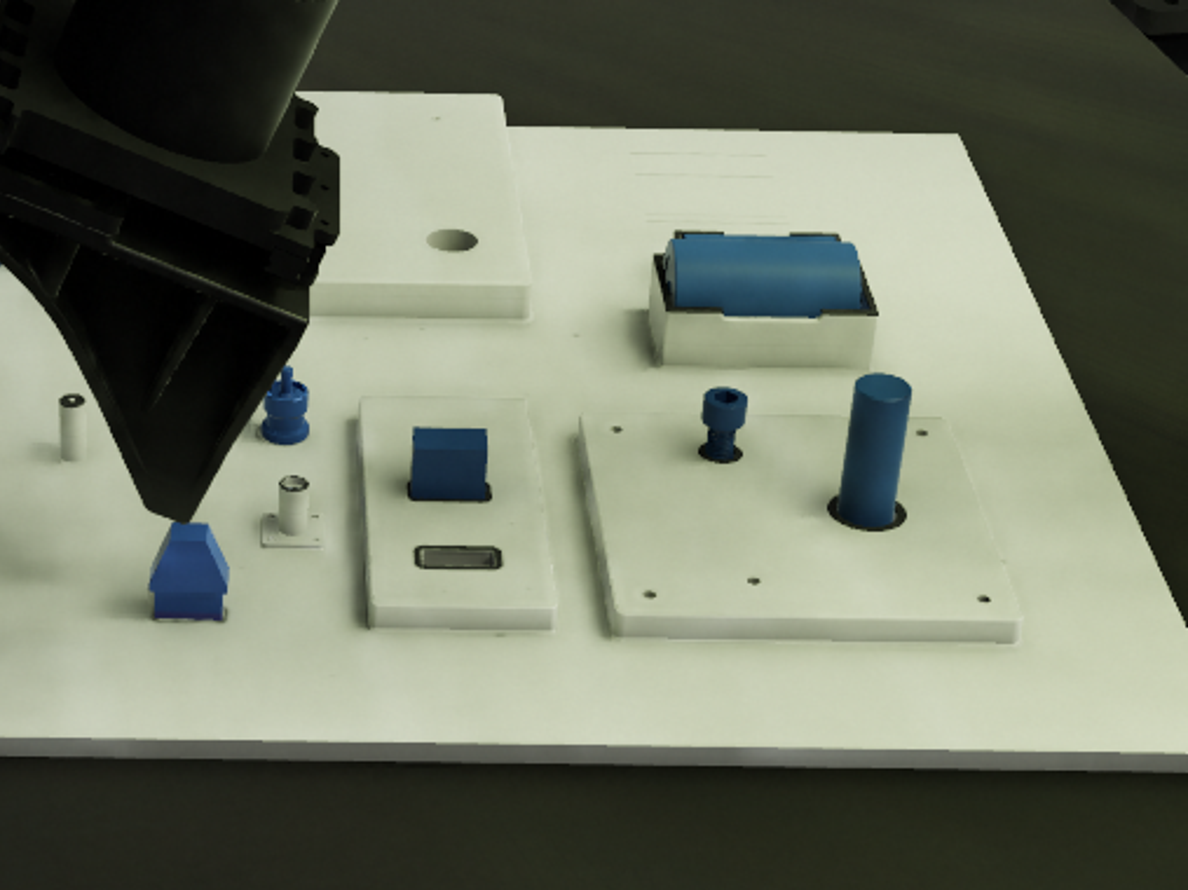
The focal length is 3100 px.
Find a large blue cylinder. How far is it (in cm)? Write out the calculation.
Pixel: (833, 270)
Edges: (762, 241), (762, 317)
Size in pixels = 317 - 241 = 76 px
Actual size ~ 2.5 cm
Distance = focal length * actual size / size in pixels = 3100 * 2.5 / 76 = 102.0 cm
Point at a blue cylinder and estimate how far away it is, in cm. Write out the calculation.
Pixel: (877, 401)
Edges: (863, 526), (885, 372)
Size in pixels = sqrt((885 - 863)**2 + (526 - 372)**2) = 156 px
Actual size ~ 4.4 cm
Distance = focal length * actual size / size in pixels = 3100 * 4.4 / 156 = 87.4 cm
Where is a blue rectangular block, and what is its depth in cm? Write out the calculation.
Pixel: (434, 462)
Edges: (410, 462), (487, 462)
Size in pixels = 487 - 410 = 77 px
Actual size ~ 2.2 cm
Distance = focal length * actual size / size in pixels = 3100 * 2.2 / 77 = 88.6 cm
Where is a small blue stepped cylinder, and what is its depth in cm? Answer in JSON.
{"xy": [291, 399], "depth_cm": 91.2}
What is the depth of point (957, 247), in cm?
104.3
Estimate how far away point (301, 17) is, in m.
0.725
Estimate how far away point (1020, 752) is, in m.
0.795
